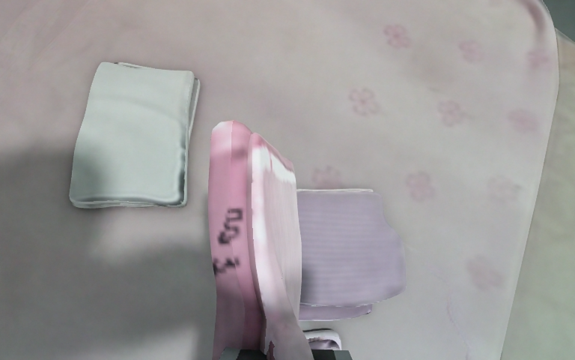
Input: Could you estimate how far the point at (505, 289) is from the camera? Tell me briefly.
Output: About 0.380 m.
Input: Say how far the point at (22, 335) is from the point at (70, 119). Tell me briefly.
Output: Looks like 0.237 m.
Input: How far does the point at (22, 335) lie from the point of view of this shot? Tell me briefly.
Output: 0.244 m.
Input: Out of the point at (70, 119) and the point at (327, 70), which is closer in? Tell me briefly.
Output: The point at (70, 119), it seems.
